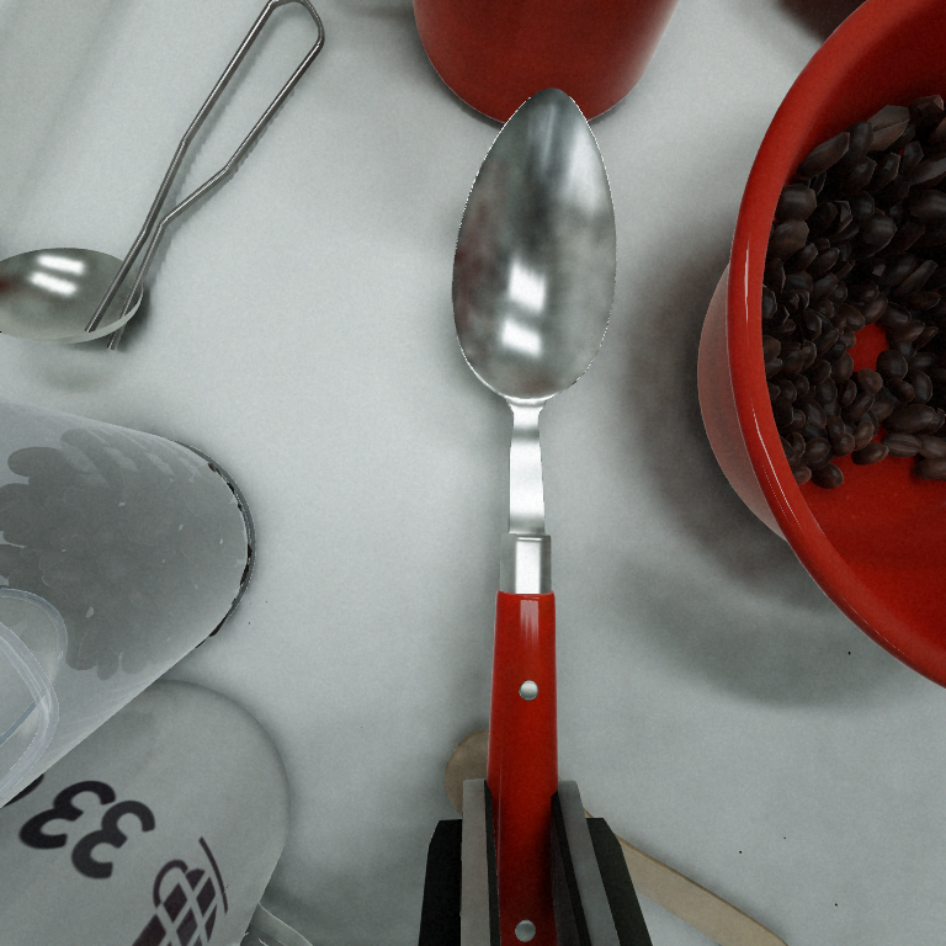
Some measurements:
Q: in the gripper's frame, how should the end effector translate to align with the dark beans seen at column 849, row 391? A rough figure will do.
Answer: Move the gripper 11 cm right and 10 cm up.
Describe the move, relative to the hand, that would put the fingertips at the small steel utensil seen at column 75, row 286. A rough figure will do.
Answer: Estimate: 13 cm left, 13 cm up and 5 cm forward.
From this vantage point, how far off is the dark beans seen at column 849, row 391? A rough figure will do.
Answer: It's 12 cm away.
